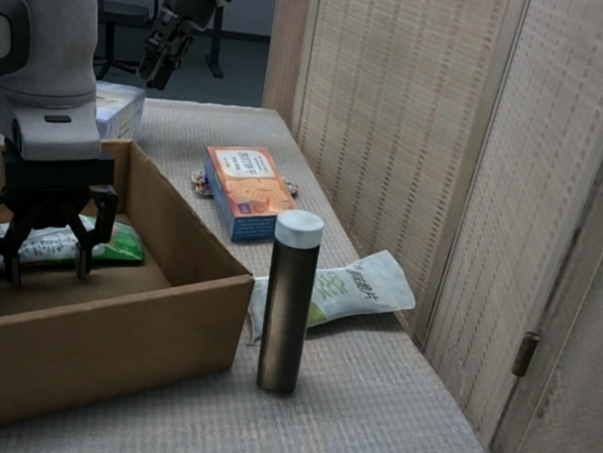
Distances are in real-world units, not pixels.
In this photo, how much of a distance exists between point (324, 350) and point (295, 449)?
14.1 centimetres

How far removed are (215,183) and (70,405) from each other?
446 mm

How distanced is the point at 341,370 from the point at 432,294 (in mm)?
521

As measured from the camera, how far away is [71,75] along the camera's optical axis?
0.536 meters

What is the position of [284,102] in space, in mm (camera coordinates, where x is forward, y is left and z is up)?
(1458, 41, 301)

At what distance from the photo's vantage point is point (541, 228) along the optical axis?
559 millimetres

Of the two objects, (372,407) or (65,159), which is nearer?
(65,159)

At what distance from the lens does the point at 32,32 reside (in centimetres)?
50.1

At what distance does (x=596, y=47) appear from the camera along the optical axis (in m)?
0.516

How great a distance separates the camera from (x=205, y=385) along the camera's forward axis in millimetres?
559

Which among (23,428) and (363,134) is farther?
(363,134)

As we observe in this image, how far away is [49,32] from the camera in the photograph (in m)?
0.506

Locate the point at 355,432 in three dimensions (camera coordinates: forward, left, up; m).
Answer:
(0.536, -0.049, -0.183)

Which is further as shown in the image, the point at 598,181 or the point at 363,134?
the point at 363,134

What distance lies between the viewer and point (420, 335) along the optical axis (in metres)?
1.129

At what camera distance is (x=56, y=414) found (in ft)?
1.646

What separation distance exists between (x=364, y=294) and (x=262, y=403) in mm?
186
